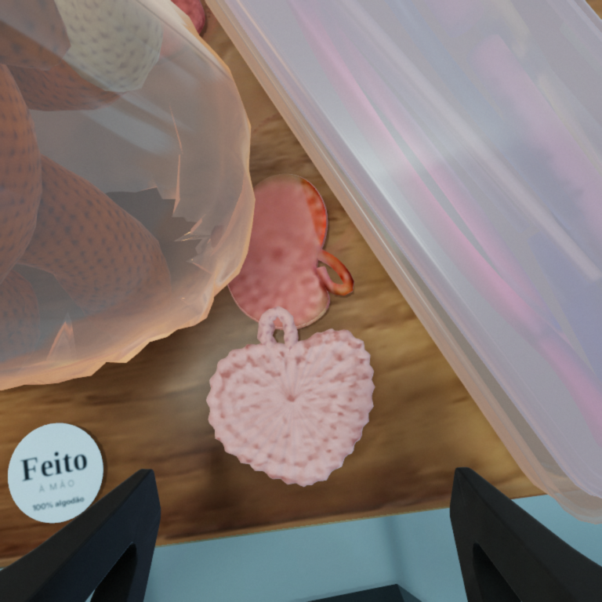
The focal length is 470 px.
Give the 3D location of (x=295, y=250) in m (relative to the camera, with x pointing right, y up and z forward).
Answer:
(-0.002, 0.016, 0.149)

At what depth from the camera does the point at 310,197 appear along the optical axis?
15.0 cm

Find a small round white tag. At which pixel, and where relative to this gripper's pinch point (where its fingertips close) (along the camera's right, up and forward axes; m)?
(56, 480), offset (-0.074, -0.012, 0.036)

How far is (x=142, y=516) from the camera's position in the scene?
97 millimetres

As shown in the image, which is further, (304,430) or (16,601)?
(304,430)

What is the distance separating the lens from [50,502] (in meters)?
0.142

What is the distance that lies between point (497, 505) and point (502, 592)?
0.061 feet

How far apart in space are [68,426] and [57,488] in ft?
0.060

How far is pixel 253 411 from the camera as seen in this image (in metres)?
0.141

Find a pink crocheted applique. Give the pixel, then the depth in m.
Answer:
(286, 209), 0.150 m

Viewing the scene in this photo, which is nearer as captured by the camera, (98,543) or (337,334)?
(98,543)

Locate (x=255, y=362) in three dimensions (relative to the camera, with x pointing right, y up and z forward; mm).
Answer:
(-14, -19, 144)

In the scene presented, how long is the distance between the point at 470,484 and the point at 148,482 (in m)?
0.066

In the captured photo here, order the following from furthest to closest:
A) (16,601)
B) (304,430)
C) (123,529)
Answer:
(304,430), (123,529), (16,601)

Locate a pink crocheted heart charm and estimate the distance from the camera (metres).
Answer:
(314, 407), 0.141 metres

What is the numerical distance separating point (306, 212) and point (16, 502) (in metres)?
0.124

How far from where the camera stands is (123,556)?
0.094 meters

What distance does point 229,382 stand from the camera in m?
0.143

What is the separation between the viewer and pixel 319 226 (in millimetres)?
149

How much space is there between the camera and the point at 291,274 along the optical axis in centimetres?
14.8
